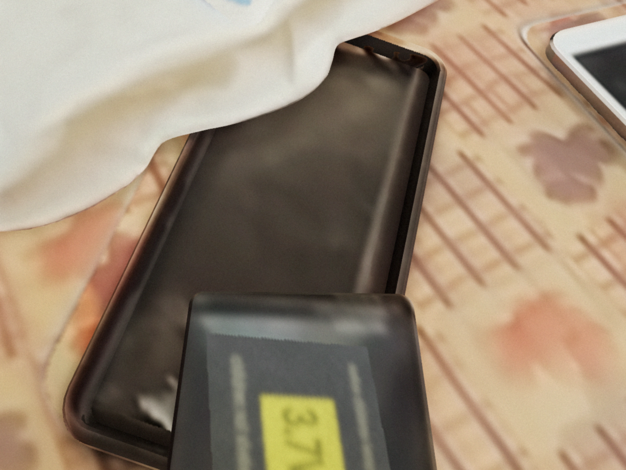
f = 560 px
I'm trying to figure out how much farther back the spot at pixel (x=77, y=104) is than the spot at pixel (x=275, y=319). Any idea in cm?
7.8 cm
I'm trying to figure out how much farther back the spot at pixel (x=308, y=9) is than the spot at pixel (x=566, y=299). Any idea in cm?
4.3 cm
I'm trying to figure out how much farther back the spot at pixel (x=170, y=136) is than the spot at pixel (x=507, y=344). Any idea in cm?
2.7 cm
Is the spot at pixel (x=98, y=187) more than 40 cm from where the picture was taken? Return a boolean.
false
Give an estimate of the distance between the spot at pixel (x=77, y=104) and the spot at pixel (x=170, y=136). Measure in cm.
3.3 cm
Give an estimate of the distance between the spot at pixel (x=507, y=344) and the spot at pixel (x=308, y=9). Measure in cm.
14.8 cm
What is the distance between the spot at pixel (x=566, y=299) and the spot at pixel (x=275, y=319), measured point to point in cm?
11.0 cm
